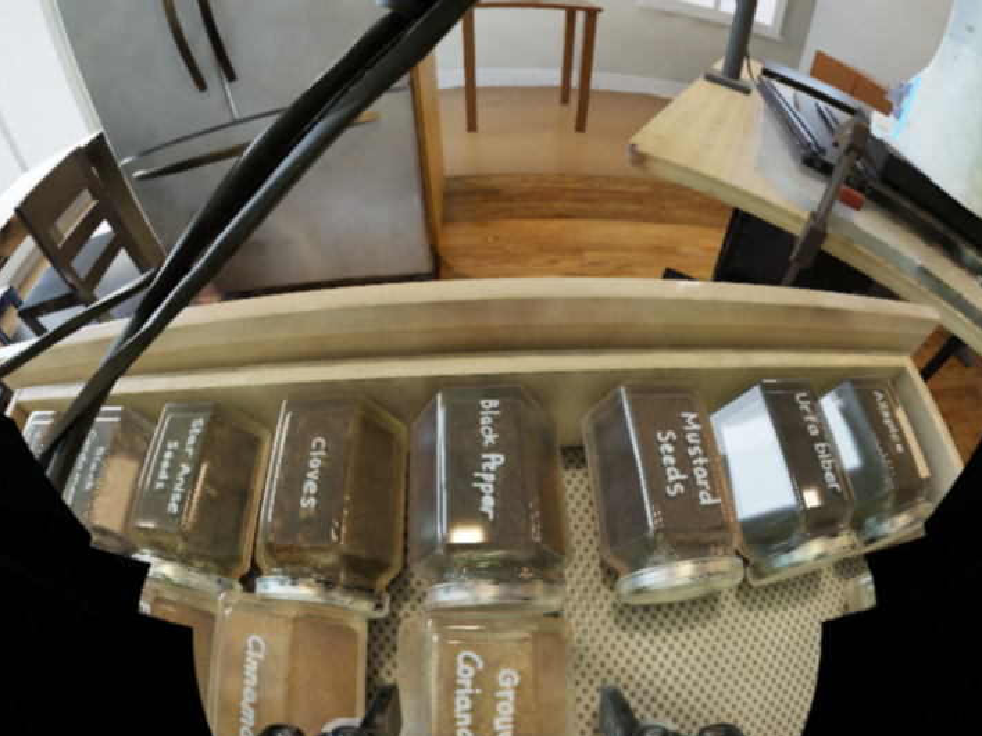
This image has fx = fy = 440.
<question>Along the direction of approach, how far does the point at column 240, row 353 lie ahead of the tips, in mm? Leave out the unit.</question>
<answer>28</answer>
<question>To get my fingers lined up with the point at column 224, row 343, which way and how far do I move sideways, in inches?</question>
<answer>left 5.5</answer>
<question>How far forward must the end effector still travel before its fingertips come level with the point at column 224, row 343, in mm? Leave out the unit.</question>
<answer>20</answer>
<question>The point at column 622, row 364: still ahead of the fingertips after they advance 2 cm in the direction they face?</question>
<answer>Yes.</answer>
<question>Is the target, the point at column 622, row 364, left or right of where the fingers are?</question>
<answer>right</answer>
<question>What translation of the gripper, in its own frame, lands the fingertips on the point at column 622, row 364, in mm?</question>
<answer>right 58, up 144, forward 31</answer>
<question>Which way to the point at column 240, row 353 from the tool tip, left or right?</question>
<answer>left</answer>
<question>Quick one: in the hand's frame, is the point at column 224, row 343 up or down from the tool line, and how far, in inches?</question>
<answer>up 6.1</answer>
